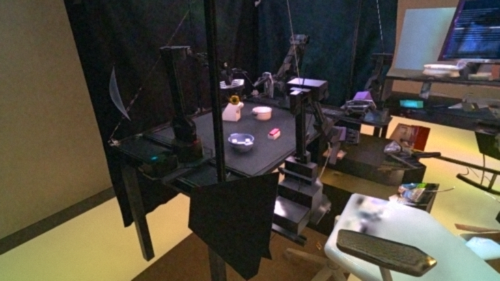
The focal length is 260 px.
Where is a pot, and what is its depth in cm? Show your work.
Location: (235, 148)
Edges: (229, 142), (253, 142)
Apparent span = 253 - 229 = 24 px
Real span ~ 11.1 cm
Distance = focal length * real span / apparent span = 260 * 11.1 / 24 = 120.2 cm
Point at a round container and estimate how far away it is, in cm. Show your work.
Location: (258, 113)
Edges: (250, 113), (271, 113)
Apparent span = 271 - 250 = 21 px
Real span ~ 12.7 cm
Distance = focal length * real span / apparent span = 260 * 12.7 / 21 = 157.2 cm
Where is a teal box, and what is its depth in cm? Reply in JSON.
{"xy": [405, 103], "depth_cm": 176.2}
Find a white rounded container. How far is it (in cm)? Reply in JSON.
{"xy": [443, 72], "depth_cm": 158.1}
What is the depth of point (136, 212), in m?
1.41
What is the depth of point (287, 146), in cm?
124.6
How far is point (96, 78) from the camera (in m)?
1.13
